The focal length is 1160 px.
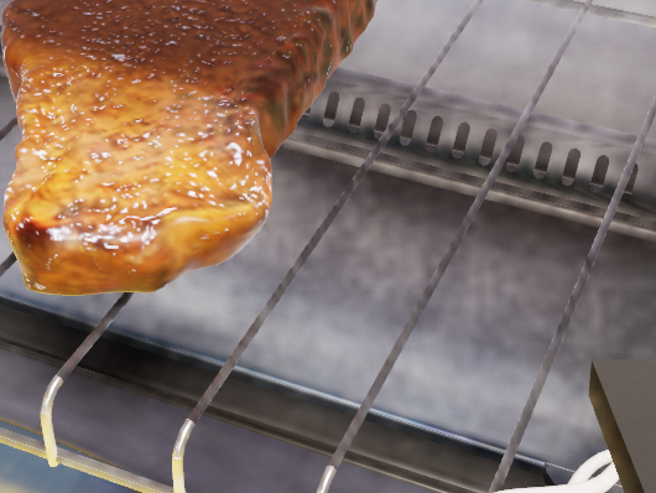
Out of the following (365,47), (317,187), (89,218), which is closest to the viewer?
(89,218)

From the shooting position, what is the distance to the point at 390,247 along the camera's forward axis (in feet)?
0.836

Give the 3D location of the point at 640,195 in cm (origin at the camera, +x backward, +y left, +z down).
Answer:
(-25.2, -6.8, -1.1)

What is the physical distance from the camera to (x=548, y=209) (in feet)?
0.855

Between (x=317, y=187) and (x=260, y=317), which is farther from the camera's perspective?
(x=317, y=187)

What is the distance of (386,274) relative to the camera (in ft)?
0.814

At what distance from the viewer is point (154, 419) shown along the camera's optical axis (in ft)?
0.704

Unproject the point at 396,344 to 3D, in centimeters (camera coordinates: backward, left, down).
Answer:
(-17.6, -1.0, 1.5)

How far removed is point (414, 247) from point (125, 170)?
89 mm

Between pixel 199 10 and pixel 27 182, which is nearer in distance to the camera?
pixel 27 182

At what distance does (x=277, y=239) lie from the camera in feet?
0.844

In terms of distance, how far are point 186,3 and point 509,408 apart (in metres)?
0.098

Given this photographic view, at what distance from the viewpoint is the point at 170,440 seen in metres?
0.210

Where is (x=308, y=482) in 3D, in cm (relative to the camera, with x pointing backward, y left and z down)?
(-20.2, 0.3, 4.2)

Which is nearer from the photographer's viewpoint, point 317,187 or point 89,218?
point 89,218

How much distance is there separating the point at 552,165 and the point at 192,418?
0.124 meters

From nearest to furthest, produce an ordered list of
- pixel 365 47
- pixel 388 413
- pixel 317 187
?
pixel 388 413, pixel 317 187, pixel 365 47

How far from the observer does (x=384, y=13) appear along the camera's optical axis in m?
0.333

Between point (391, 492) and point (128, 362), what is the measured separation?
2.35 inches

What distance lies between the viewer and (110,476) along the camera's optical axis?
173 mm

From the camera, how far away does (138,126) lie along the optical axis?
0.192m

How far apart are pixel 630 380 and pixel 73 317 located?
0.546 feet

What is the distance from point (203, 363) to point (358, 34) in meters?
0.074
